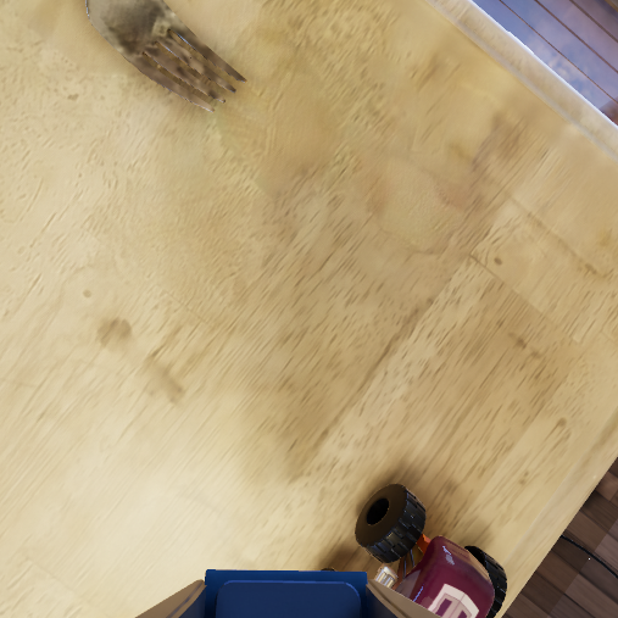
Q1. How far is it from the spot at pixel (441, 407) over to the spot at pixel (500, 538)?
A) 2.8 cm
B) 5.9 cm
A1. B) 5.9 cm

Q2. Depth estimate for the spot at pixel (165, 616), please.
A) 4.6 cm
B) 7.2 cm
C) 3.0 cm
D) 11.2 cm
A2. B) 7.2 cm

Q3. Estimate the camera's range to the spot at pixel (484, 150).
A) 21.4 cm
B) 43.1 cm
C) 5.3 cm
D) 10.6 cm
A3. A) 21.4 cm

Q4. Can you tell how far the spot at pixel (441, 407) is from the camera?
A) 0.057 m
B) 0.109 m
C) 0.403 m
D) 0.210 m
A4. D) 0.210 m

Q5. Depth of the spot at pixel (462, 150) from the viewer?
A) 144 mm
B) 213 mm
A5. B) 213 mm

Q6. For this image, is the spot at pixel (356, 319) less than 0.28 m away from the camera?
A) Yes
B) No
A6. A) Yes

